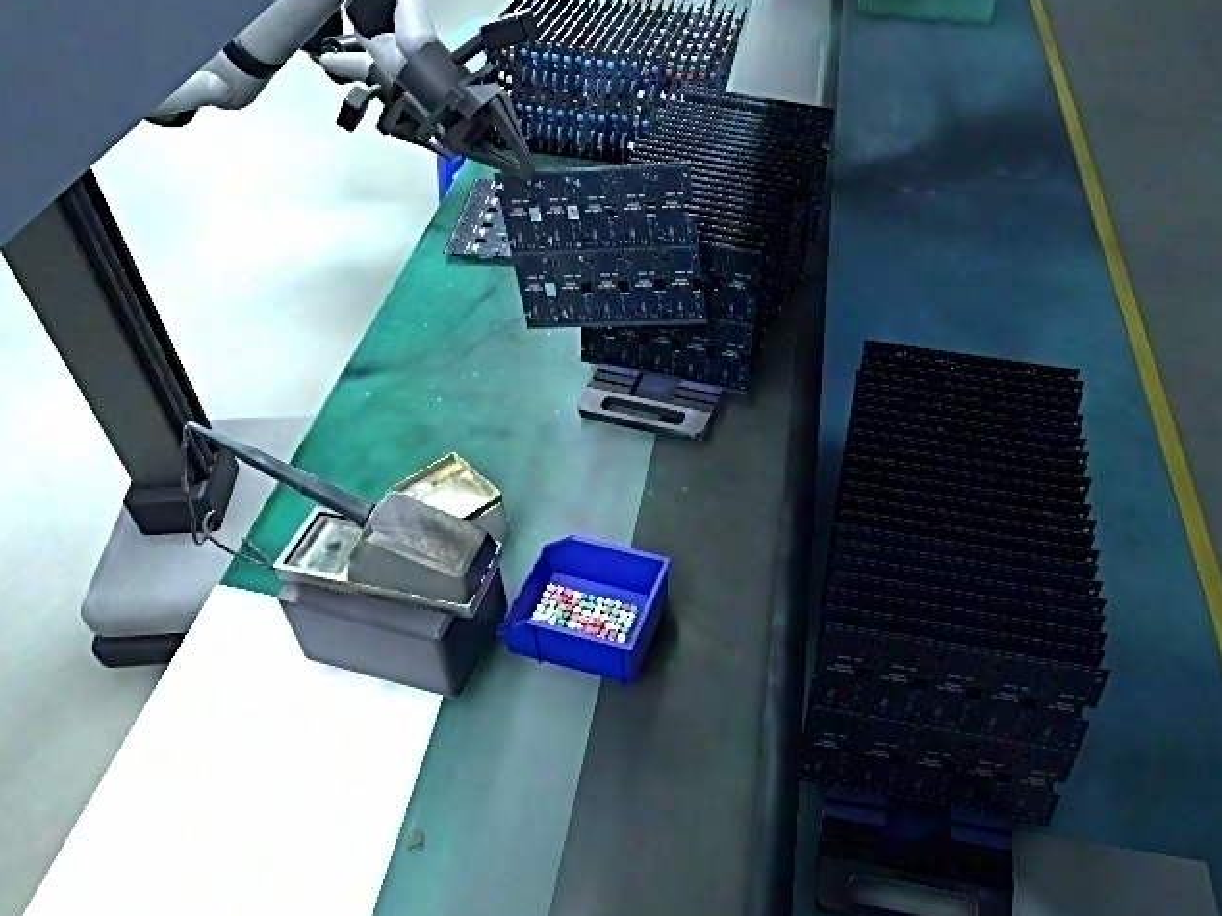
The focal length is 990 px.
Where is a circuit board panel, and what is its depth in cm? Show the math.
Position in the image: (649, 306)
Endpoints: (510, 252), (698, 242)
Size in the image = sqrt((698 - 510)^2 + (252 - 242)^2) = 188 px
Physical size: about 20.0 cm
Depth = focal length * physical size / size in the image = 990 * 20.0 / 188 = 105.3 cm
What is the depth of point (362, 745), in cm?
82.5
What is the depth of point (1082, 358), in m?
1.23
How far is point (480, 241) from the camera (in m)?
1.35
